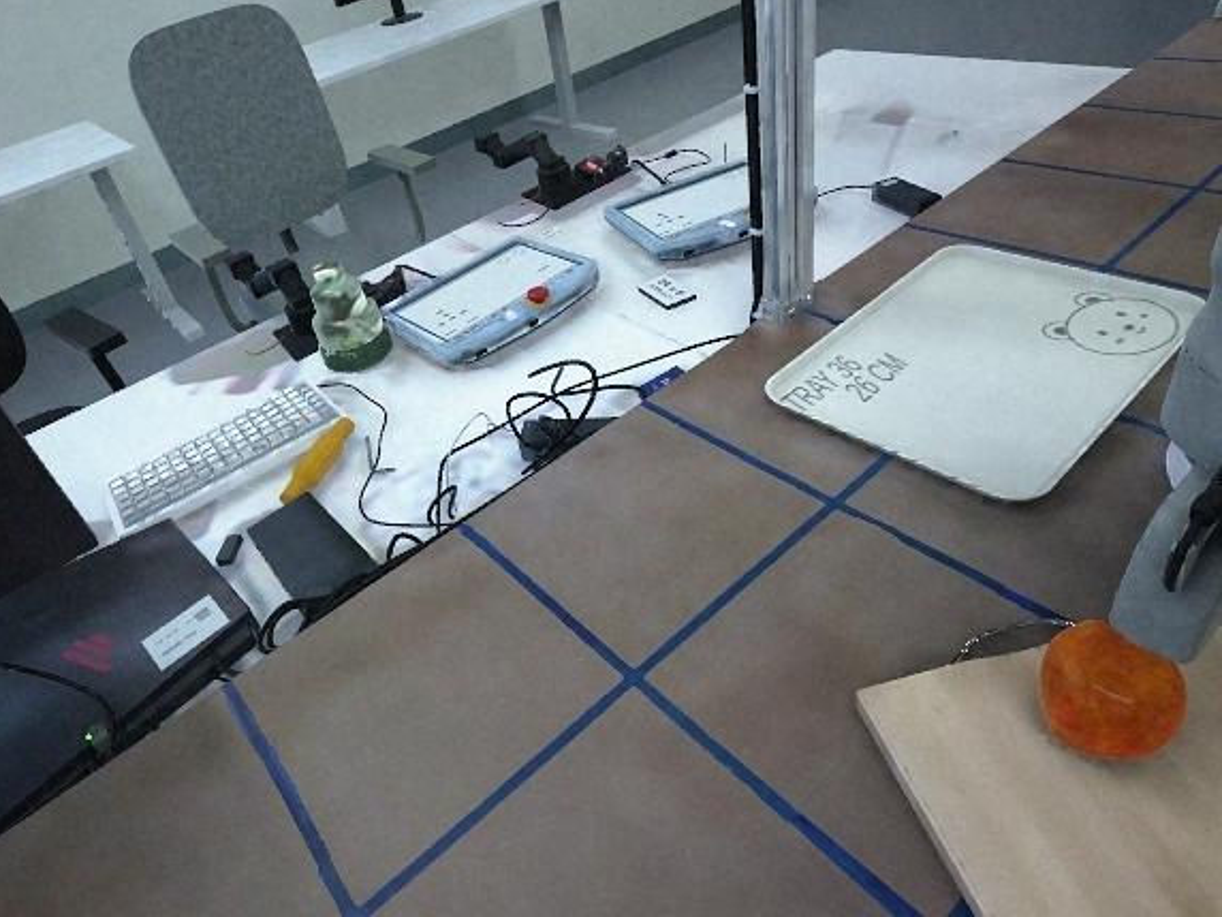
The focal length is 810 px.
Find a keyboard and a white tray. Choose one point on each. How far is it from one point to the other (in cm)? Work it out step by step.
Keyboard: pixel (268, 432), depth ≈ 105.6 cm
White tray: pixel (970, 351), depth ≈ 82.4 cm
Difference in the image plane ≈ 80.1 cm
Depth difference = 105.6 - 82.4 = 23.2 cm
Distance = sqrt(difference in the image plane^2 + depth difference^2) = sqrt(80.1^2 + 23.2^2) = 83.4 cm
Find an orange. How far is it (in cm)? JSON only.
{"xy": [1111, 708], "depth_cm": 44.2}
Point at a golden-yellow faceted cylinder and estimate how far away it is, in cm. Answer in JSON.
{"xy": [321, 462], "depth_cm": 98.6}
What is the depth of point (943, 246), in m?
1.00
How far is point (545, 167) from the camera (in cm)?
157.0
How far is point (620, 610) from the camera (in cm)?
65.2
